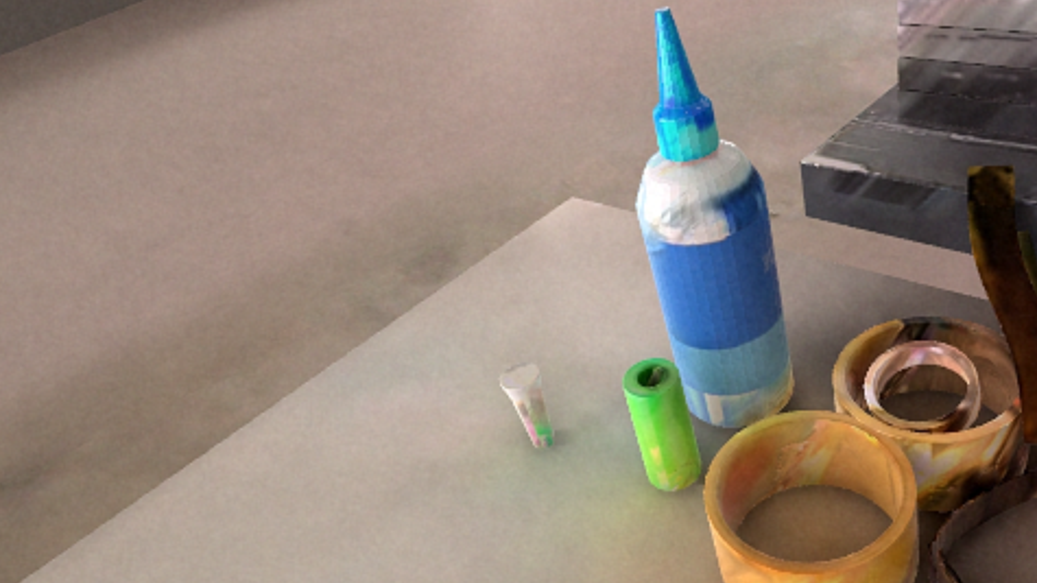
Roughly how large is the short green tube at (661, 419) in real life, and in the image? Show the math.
Actual span: about 6.8 cm
Edge pixels: (646, 359), (678, 488)
Apparent span = sqrt((678 - 646)^2 + (488 - 359)^2) = 133 px
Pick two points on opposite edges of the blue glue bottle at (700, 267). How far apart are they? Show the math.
Actual span: about 5.8 cm
Edge pixels: (655, 279), (774, 249)
Apparent span = sqrt((774 - 655)^2 + (279 - 249)^2) = 123 px
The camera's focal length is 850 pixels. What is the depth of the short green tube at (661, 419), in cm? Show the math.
Depth = focal length * actual span / apparent span = 850 * 6.8 / 133 = 43.5 cm
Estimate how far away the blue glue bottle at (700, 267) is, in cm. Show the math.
Depth = focal length * actual span / apparent span = 850 * 5.8 / 123 = 40.1 cm
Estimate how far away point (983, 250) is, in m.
0.389
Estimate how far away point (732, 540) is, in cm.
34.0
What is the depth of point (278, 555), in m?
0.449
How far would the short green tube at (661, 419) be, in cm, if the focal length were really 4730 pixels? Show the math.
Depth = focal length * actual span / apparent span = 4730 * 6.8 / 133 = 241.8 cm
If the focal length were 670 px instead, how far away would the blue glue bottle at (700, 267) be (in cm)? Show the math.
Depth = focal length * actual span / apparent span = 670 * 5.8 / 123 = 31.6 cm
